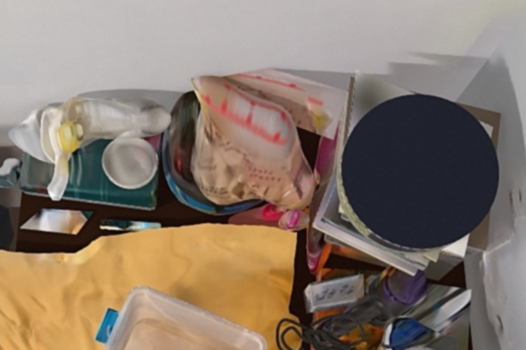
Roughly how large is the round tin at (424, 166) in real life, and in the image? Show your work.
True size ≈ 26.8 cm
Endpoints: (359, 232), (474, 117)
Size in pixels = √((474 − 359)² + (232 − 117)²) = 163 px
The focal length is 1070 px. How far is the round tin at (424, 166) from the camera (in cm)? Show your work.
Depth = focal length × true size ÷ size in pixels = 1070 × 26.8 ÷ 163 = 175.9 cm
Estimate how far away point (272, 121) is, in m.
1.930
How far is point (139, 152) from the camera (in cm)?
200.9
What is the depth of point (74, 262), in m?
2.027
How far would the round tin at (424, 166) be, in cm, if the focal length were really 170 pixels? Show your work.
Depth = focal length × true size ÷ size in pixels = 170 × 26.8 ÷ 163 = 28.0 cm
